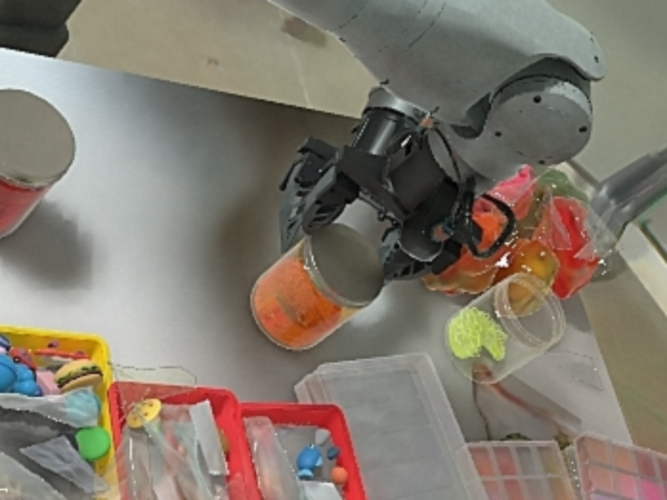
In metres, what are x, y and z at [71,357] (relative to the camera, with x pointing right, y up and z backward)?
(-0.200, -0.082, -0.992)

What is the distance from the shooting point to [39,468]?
93.7 centimetres

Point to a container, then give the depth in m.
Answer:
[190,479], 0.968 m

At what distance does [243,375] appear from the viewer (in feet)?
3.771

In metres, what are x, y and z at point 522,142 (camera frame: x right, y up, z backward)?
(0.141, 0.081, -0.966)

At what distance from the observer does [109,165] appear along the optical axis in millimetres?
1179

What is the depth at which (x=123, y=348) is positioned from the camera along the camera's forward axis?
1086mm

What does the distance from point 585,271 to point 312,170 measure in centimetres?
37.4

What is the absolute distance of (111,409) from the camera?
97.9 cm

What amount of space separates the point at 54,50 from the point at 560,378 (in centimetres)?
64.8

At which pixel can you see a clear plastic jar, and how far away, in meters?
(509, 325), 1.264 meters

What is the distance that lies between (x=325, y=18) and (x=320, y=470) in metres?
0.399

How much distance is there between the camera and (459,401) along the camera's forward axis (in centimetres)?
129.8

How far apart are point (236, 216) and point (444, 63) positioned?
15.50 inches

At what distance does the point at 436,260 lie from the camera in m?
1.123

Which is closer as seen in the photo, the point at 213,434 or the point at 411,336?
the point at 213,434

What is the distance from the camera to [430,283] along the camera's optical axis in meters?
1.350
